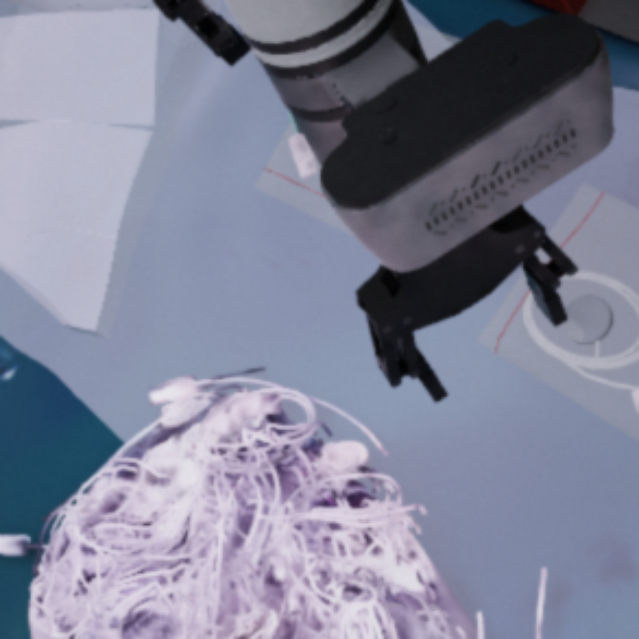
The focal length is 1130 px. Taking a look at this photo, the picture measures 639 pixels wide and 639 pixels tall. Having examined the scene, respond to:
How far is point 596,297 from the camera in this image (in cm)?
64.9

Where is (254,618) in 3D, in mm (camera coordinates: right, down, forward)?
(-35, 159, 610)

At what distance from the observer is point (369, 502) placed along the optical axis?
2.097ft

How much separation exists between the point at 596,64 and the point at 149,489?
0.495 meters

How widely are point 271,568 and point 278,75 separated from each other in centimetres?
32.6

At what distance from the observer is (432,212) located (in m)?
0.359

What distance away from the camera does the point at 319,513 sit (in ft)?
1.963

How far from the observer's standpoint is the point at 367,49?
0.396 meters

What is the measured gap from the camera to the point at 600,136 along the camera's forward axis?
0.368 meters

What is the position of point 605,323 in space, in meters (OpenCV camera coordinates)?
(0.159, 0.002, 0.642)

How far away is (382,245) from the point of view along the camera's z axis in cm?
36.2

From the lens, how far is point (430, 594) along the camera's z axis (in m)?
0.584

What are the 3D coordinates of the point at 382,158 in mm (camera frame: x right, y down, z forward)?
(20, -51, 355)

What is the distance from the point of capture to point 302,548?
630 millimetres
